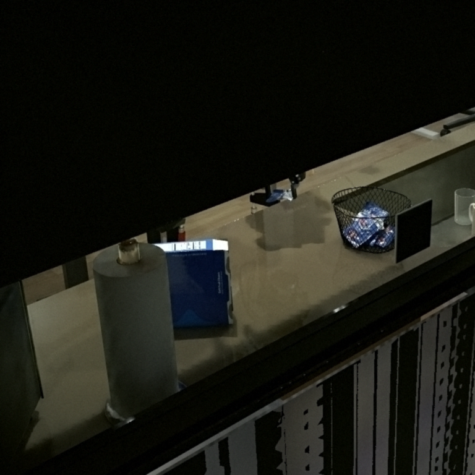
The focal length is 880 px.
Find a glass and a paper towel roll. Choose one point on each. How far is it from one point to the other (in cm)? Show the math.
Glass: pixel (469, 194), depth ≈ 273.8 cm
Paper towel roll: pixel (149, 316), depth ≈ 148.7 cm
Gap in the image plane ≈ 91.3 cm
Depth gap = 273.8 − 148.7 = 125.1 cm
Straight-line distance = √(gap in the image plane² + depth gap²) = √(91.3² + 125.1²) = 154.9 cm
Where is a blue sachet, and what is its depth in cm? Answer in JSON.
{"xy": [277, 194], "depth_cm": 218.1}
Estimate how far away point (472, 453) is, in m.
2.278
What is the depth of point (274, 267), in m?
2.094
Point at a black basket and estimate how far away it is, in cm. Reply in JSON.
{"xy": [346, 241], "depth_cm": 216.9}
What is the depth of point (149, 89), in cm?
123.7
